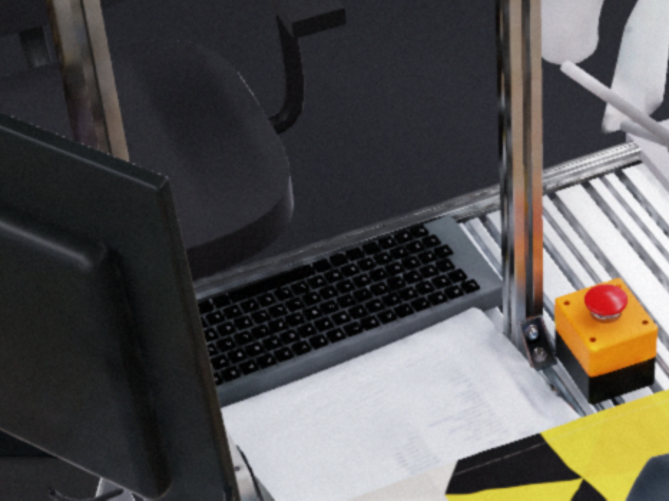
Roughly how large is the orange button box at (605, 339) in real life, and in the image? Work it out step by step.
Actual size ~ 10.9 cm
Edge pixels: (588, 288), (624, 394)
Apparent size = sqrt((624 - 588)**2 + (394 - 288)**2) = 112 px
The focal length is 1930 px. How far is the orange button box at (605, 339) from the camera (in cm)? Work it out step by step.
Depth = focal length * actual size / apparent size = 1930 * 10.9 / 112 = 187.8 cm
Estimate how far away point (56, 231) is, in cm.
129.8
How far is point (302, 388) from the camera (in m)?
1.821
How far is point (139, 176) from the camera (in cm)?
122.6
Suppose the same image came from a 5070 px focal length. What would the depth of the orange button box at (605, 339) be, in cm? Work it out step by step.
Depth = focal length * actual size / apparent size = 5070 * 10.9 / 112 = 493.4 cm
